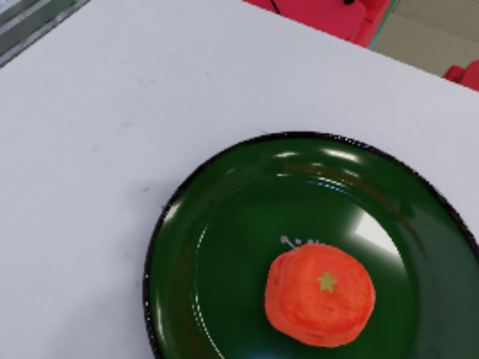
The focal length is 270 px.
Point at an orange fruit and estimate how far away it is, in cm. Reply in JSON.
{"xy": [300, 295], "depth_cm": 14.5}
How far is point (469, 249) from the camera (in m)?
0.18
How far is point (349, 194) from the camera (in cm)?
22.3
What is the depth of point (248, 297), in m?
0.19
